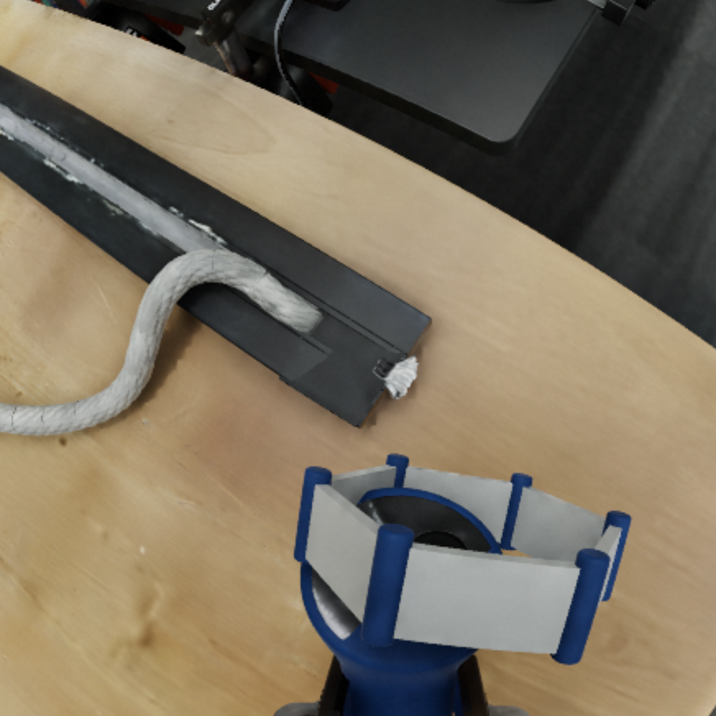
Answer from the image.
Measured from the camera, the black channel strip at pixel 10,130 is 35 centimeters away.
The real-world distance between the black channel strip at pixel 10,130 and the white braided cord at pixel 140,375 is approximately 25 centimeters.
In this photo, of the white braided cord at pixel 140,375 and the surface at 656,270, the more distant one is the surface at 656,270.
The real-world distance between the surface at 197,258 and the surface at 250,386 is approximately 8 centimeters.
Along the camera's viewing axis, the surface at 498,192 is 107 centimeters out.
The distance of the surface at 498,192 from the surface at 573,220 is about 16 centimeters.
